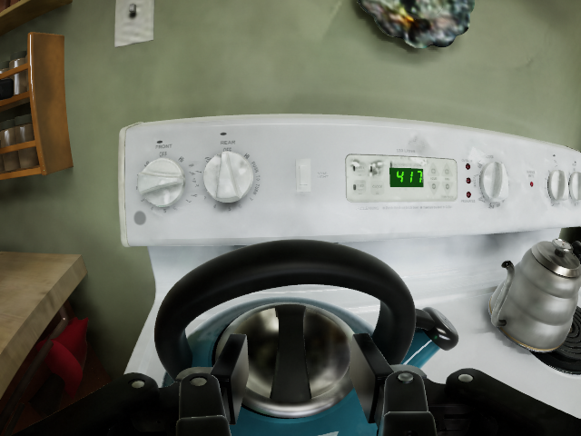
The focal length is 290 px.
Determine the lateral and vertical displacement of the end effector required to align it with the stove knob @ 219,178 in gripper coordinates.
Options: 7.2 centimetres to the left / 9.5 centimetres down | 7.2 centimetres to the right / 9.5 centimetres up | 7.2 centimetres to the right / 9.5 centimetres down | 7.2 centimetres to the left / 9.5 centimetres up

7.2 centimetres to the left / 9.5 centimetres up

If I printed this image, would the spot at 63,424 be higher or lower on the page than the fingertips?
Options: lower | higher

lower

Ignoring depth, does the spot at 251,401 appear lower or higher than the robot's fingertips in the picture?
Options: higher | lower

lower

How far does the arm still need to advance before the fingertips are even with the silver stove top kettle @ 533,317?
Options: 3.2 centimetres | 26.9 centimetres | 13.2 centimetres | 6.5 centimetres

13.2 centimetres

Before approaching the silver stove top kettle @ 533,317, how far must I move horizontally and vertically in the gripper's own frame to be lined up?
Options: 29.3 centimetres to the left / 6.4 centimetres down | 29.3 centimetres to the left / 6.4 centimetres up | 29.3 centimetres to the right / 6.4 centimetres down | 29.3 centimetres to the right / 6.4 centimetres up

29.3 centimetres to the right / 6.4 centimetres down

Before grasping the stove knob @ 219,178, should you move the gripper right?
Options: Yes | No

No

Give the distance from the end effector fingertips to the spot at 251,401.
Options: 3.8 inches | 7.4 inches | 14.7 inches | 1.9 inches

1.9 inches

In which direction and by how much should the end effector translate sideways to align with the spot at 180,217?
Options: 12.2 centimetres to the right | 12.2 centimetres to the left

12.2 centimetres to the left

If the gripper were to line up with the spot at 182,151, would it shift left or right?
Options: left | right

left

